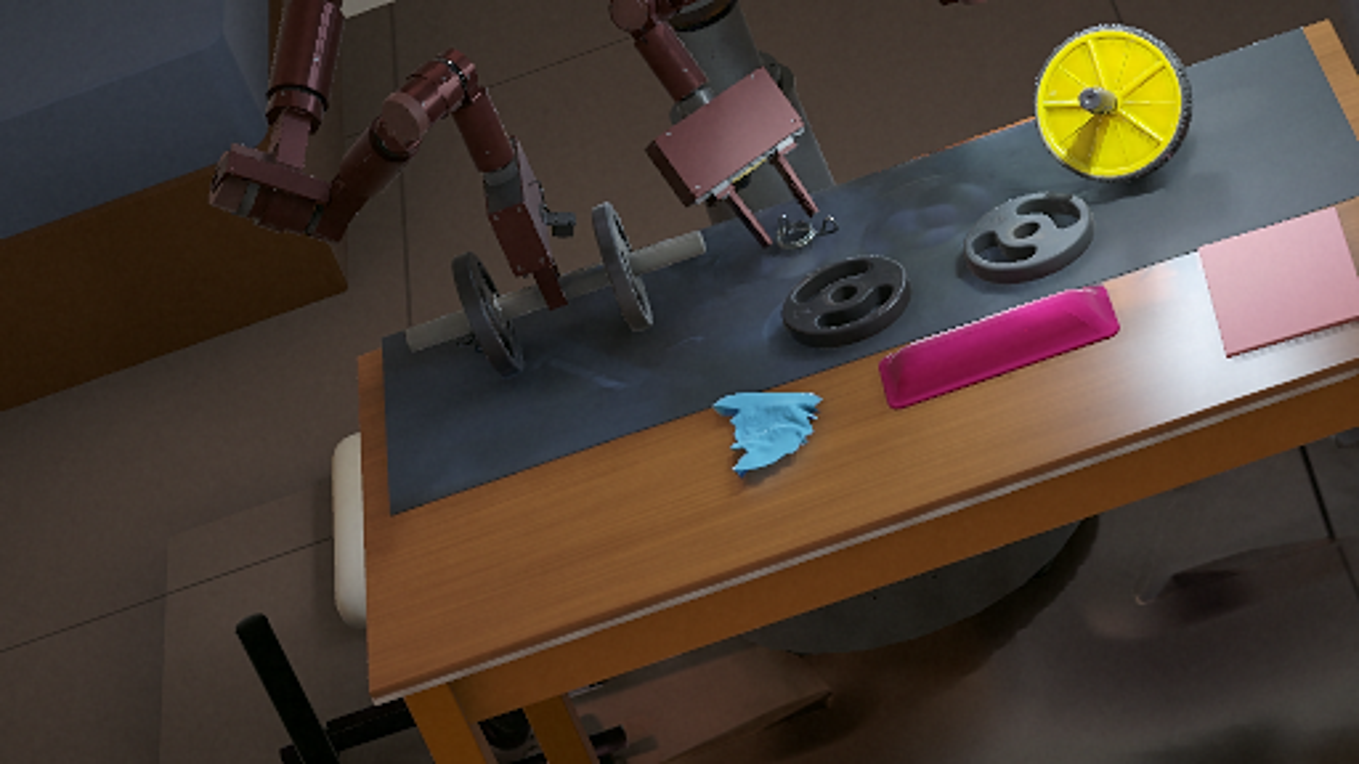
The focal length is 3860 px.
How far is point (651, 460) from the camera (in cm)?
411.7
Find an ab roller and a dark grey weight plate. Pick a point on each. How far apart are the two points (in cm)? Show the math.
Ab roller: pixel (1092, 102), depth ≈ 410.4 cm
Dark grey weight plate: pixel (856, 282), depth ≈ 422.1 cm
Offset in the image plane ≈ 31.0 cm
Depth offset = 422.1 - 410.4 = 11.7 cm
Distance = √(offset in the image plane² + depth offset²) = √(31.0² + 11.7²) = 33.1 cm
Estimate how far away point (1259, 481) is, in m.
4.975
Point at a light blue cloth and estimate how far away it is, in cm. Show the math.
Pixel: (763, 415)
Opposite edges: (735, 437), (817, 409)
Size in the image = √((817 - 735)² + (437 - 409)²) = 87 px
True size ≈ 9.1 cm
Depth = focal length · true size / size in the image = 3860 · 9.1 / 87 = 403.7 cm
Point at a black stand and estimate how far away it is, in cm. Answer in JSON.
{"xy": [266, 656], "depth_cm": 490.2}
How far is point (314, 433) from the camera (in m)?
5.863
